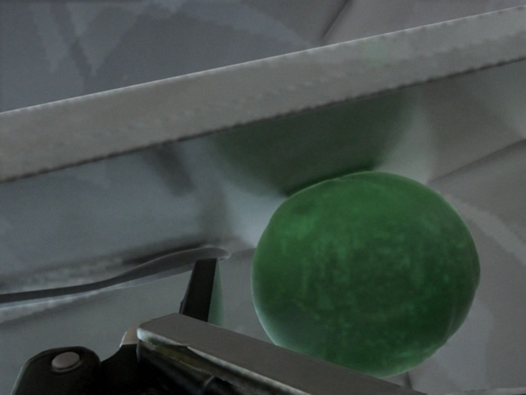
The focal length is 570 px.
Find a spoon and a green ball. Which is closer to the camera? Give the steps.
Spoon: at (177, 260), depth ≈ 21.3 cm
Green ball: at (418, 272), depth ≈ 13.3 cm
Depths: 13.3 < 21.3
Answer: green ball
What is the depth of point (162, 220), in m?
0.14
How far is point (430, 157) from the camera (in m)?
0.18
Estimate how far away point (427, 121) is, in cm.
11.8
